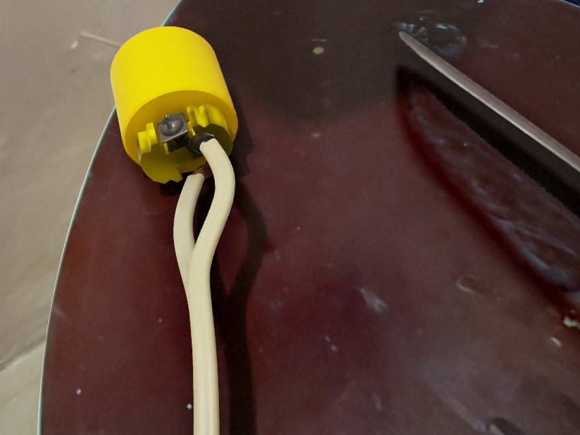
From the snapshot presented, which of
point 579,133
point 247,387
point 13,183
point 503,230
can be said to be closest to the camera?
point 247,387

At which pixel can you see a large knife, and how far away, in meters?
[425,55], 0.208 meters

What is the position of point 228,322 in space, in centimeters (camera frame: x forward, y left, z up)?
(17.0, 1.5, -2.6)

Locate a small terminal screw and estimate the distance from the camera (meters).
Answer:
[168,124], 0.178 meters

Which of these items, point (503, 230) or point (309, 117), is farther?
point (309, 117)

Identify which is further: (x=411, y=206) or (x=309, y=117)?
(x=309, y=117)

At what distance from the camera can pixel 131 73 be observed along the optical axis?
0.185 meters

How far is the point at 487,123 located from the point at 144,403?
12.7cm

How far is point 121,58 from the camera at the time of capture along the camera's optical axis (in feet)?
0.627

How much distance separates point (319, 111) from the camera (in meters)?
0.216

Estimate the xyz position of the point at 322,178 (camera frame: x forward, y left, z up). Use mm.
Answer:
(198, -9, 11)

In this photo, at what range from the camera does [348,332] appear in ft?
0.550

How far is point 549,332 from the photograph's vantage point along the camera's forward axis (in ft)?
0.546

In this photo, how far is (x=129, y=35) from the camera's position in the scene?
24.75 inches

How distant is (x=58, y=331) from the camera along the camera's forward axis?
17.0cm

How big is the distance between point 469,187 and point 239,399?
0.285 feet

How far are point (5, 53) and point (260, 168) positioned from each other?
43.9 centimetres

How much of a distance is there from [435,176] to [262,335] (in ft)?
0.226

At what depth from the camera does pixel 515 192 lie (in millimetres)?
193
